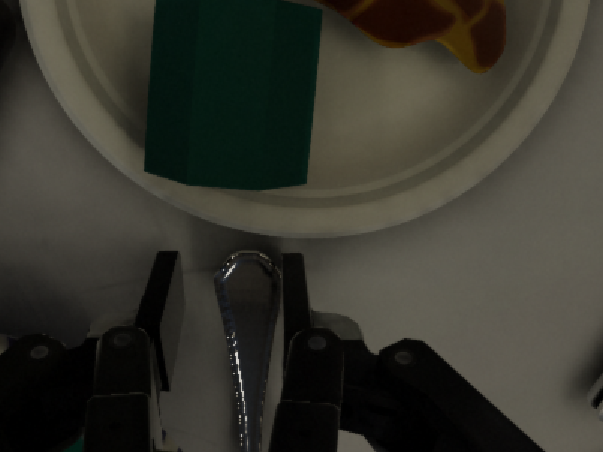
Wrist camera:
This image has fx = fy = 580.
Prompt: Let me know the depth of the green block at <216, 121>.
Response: 11.5 centimetres

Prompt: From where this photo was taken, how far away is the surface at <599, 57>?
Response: 15.9 centimetres

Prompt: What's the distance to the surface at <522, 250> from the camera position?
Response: 18.8 centimetres

